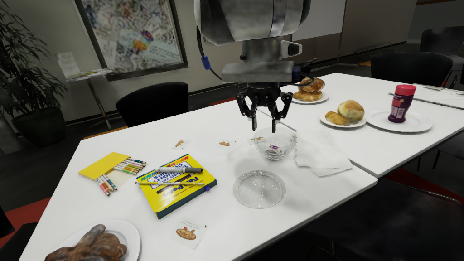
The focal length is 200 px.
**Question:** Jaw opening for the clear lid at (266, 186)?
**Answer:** 8.3 centimeters

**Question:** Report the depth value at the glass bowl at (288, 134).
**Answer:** 61.8 centimeters

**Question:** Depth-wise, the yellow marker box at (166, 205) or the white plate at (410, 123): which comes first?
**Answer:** the yellow marker box

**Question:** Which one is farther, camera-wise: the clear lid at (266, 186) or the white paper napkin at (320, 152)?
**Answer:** the white paper napkin

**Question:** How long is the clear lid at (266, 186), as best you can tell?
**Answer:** 12.4 centimeters

